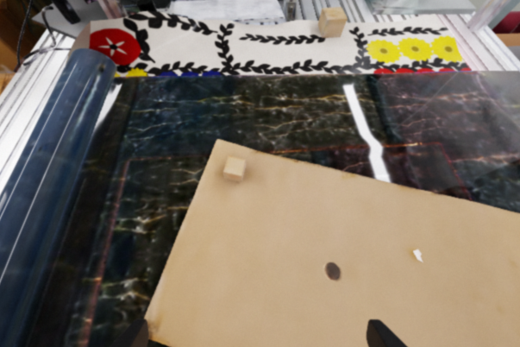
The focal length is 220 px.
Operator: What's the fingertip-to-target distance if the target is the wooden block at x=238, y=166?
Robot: about 26.3 centimetres
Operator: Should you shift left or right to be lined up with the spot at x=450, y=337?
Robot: right
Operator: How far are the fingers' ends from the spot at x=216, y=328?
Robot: about 24.9 centimetres
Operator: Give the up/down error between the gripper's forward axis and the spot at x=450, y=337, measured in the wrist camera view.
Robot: 20.6 centimetres down
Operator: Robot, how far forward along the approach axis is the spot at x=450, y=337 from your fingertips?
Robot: about 13.9 centimetres
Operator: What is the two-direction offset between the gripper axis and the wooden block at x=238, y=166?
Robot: 2.3 centimetres left, 2.5 centimetres down
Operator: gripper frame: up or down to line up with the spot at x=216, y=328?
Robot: down
